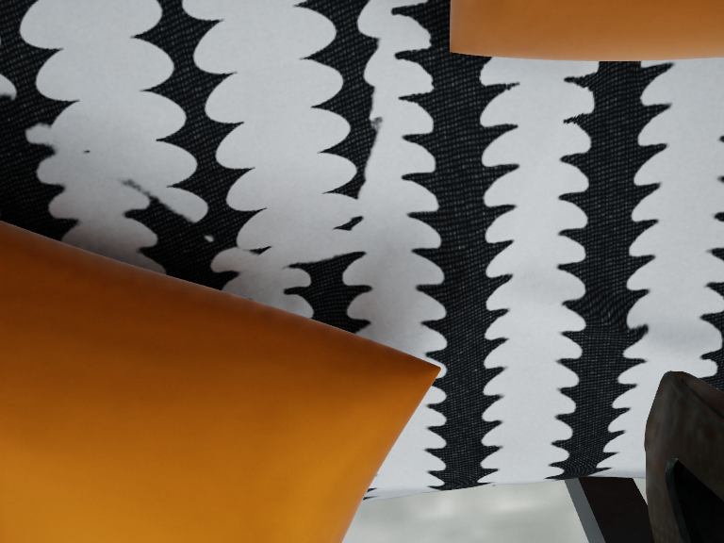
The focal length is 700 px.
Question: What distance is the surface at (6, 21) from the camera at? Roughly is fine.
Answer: 28cm.

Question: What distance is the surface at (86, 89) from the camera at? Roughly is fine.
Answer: 29cm.

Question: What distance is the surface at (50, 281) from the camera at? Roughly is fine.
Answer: 26cm.

